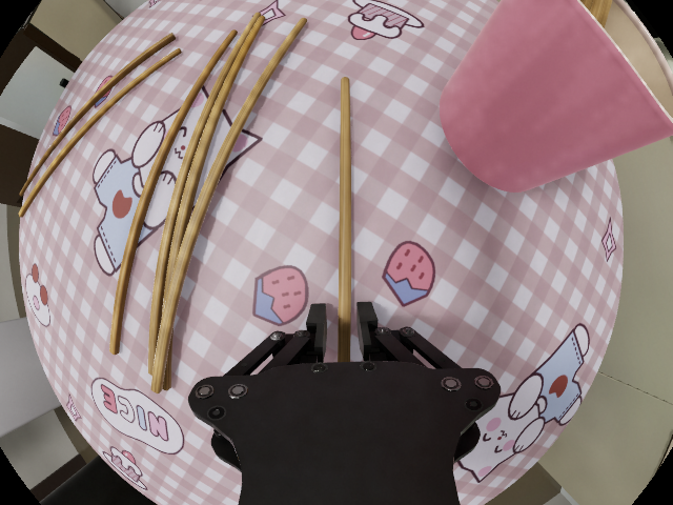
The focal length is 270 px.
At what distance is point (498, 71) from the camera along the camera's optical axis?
0.071 meters

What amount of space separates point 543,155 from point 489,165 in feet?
0.112

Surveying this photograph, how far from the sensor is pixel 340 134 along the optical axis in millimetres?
132

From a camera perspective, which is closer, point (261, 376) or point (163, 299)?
point (261, 376)

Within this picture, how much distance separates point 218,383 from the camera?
6.8cm

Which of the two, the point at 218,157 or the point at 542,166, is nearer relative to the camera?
the point at 542,166

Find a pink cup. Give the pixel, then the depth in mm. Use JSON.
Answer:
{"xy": [525, 117], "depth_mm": 74}

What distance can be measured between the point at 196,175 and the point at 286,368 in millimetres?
113

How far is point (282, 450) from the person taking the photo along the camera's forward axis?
4.7 centimetres

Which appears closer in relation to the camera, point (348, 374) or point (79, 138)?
point (348, 374)

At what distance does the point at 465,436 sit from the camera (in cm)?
6.5

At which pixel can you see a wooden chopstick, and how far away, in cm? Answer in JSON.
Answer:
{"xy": [344, 238], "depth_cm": 12.9}

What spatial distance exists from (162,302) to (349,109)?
153 millimetres

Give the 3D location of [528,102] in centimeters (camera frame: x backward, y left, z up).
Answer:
(-6.8, -6.8, 5.3)

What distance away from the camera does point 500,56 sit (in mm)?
67

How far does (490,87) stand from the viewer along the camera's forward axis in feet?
0.265

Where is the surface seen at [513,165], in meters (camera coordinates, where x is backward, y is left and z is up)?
(-0.102, -0.083, 0.041)

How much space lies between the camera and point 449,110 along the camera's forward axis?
4.70 inches
